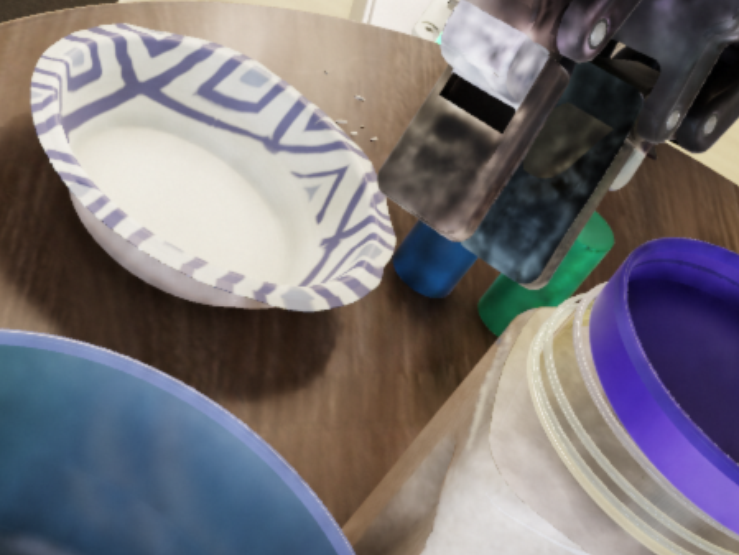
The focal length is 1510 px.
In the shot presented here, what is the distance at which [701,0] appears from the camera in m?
0.31

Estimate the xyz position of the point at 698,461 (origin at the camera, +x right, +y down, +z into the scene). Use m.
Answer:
(0.077, 0.043, 0.355)

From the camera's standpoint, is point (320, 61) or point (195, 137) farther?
point (320, 61)

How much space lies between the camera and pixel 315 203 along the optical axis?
1.999 feet

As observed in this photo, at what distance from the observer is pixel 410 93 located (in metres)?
0.74

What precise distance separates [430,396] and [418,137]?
0.31 meters

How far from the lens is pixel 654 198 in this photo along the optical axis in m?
0.80

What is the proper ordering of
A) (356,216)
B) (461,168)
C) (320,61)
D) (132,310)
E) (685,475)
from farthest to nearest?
(320,61) → (356,216) → (132,310) → (685,475) → (461,168)

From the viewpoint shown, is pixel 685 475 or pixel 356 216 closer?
pixel 685 475

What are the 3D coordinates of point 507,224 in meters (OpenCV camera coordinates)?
(0.029, -0.011, 0.319)

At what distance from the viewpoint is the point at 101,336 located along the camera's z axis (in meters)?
0.52

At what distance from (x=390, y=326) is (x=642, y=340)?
0.719 feet

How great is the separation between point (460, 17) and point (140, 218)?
1.031 feet

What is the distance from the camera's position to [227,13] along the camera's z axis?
70.9 cm

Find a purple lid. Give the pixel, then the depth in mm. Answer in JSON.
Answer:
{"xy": [660, 345], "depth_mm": 399}

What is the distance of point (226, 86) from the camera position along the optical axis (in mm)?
617

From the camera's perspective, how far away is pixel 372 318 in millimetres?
604
